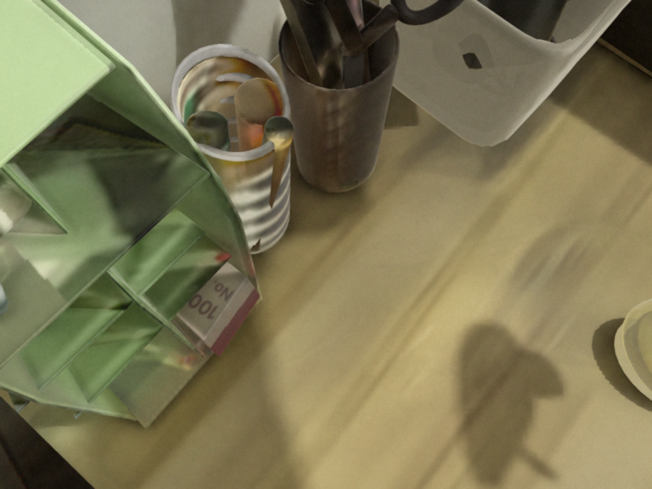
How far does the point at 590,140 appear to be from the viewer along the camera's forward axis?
1.425 ft

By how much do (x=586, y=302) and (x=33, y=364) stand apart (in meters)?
0.303

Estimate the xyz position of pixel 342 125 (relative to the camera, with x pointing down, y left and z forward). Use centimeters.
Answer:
(-6.2, -0.8, 34.2)

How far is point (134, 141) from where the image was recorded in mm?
238

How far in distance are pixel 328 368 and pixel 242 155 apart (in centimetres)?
14.5

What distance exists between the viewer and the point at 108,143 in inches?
9.58

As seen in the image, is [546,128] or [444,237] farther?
[546,128]

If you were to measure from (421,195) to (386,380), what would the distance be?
11.9 cm

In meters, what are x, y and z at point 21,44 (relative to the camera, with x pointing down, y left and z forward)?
(-0.063, 0.096, 0.210)

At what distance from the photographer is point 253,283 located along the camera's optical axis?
35.0 centimetres

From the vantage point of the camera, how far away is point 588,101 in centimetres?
44.5

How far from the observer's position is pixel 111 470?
35.2 centimetres

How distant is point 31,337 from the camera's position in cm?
19.3

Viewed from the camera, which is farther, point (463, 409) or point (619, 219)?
point (619, 219)

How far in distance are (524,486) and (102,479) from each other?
0.226 m

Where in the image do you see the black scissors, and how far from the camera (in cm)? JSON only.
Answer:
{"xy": [355, 55], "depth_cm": 33.7}

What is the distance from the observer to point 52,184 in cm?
24.0

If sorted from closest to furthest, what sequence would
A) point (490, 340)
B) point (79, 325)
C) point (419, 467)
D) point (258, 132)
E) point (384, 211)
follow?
point (79, 325) → point (258, 132) → point (419, 467) → point (490, 340) → point (384, 211)
